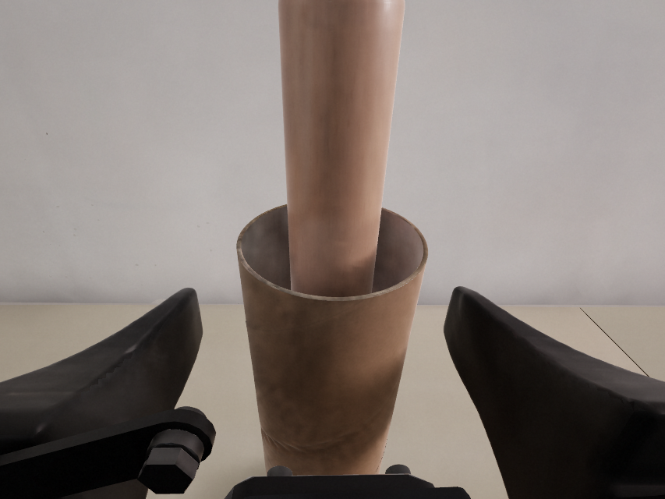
point-to-point distance pixel (631, 316)–pixel (494, 414) (cm): 51.2
point-to-point distance pixel (580, 199)–pixel (85, 169) (cm): 55.4
point-to-point distance pixel (309, 183)–pixel (222, 479) (cm): 30.2
pixel (580, 199) depth (from camera) (cm): 39.8
farther target (pixel (309, 183), pixel (268, 235)): pixel (268, 235)
camera range gap pixel (85, 169) over pixel (222, 479) (cm): 8.2
